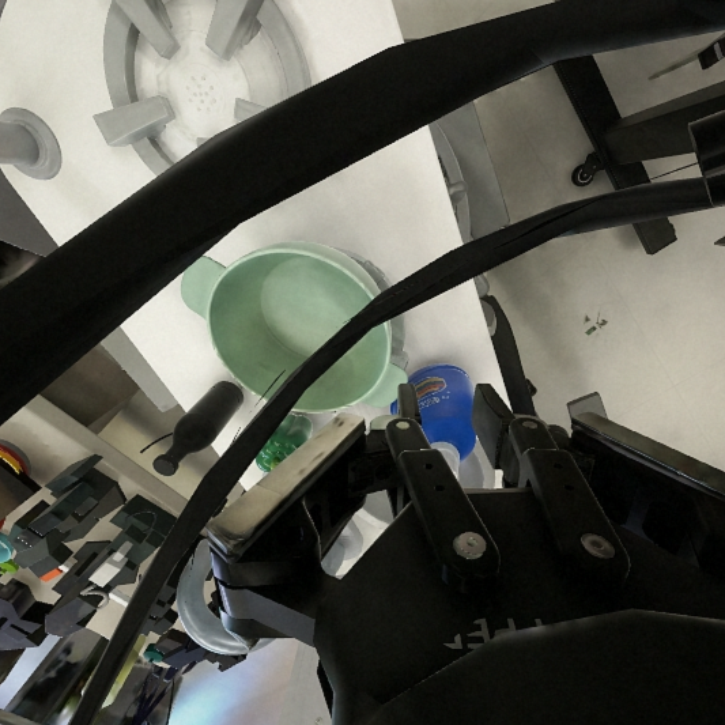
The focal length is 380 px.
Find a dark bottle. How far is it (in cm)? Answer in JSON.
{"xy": [184, 444], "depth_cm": 28.7}
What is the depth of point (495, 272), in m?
1.14
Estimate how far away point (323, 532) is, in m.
0.11
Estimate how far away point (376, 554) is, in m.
0.08
